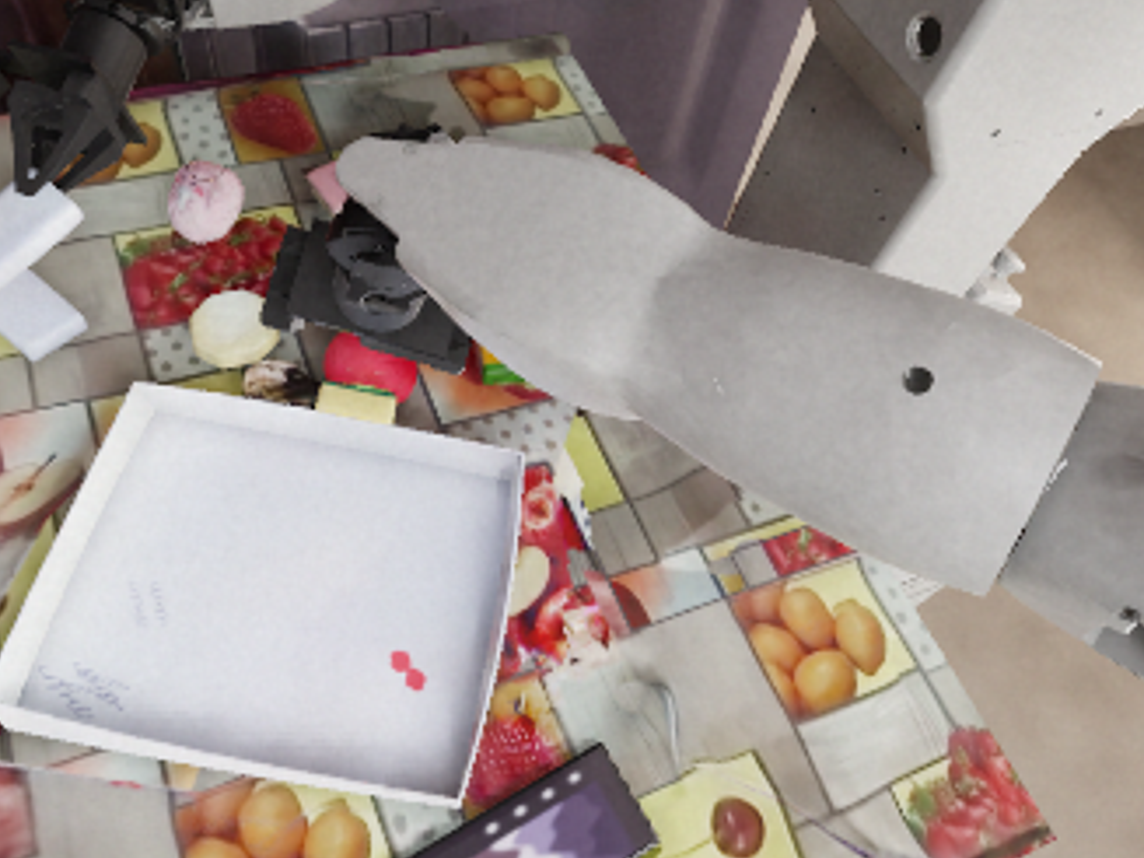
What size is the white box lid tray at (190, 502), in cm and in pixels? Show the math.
Physical size ~ 31.5 cm
Edges: (53, 549), (503, 635)
Size in pixels = sqrt((503 - 53)**2 + (635 - 549)**2) = 458 px
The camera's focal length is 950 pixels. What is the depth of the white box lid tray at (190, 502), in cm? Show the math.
Distance = focal length * physical size / size in pixels = 950 * 31.5 / 458 = 65.3 cm
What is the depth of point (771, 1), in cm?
151.1
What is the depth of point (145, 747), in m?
0.58
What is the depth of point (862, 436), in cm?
33.3
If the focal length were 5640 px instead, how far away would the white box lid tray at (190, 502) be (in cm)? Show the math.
Distance = focal length * physical size / size in pixels = 5640 * 31.5 / 458 = 387.9 cm
